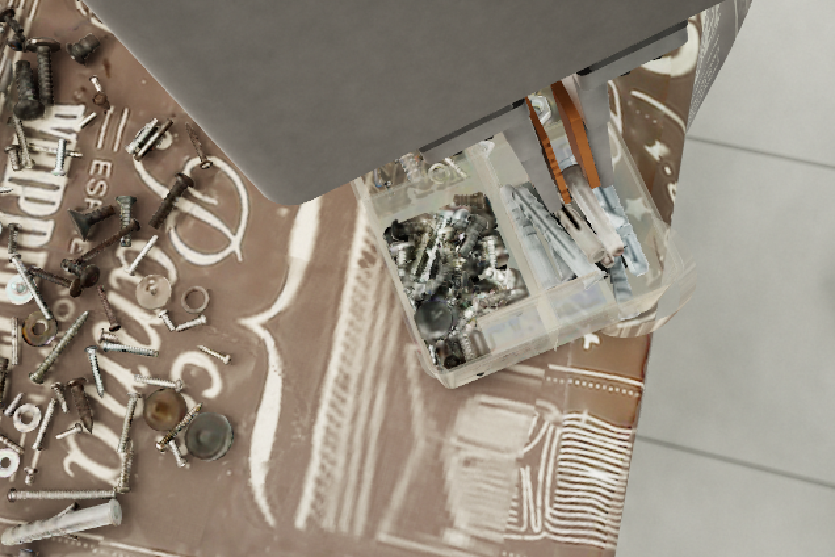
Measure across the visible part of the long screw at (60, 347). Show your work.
Physical span ≈ 2.7 cm
Edges: (32, 381), (87, 318)
Span in pixels = √((87 − 32)² + (381 − 318)²) = 84 px
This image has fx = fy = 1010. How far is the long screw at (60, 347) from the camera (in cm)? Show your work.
Depth = focal length × physical span ÷ span in pixels = 1010 × 2.7 ÷ 84 = 32.5 cm
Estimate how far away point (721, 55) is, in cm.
48.8
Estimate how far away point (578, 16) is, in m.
0.20
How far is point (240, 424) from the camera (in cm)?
33.2
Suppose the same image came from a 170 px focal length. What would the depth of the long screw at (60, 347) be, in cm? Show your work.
Depth = focal length × physical span ÷ span in pixels = 170 × 2.7 ÷ 84 = 5.5 cm
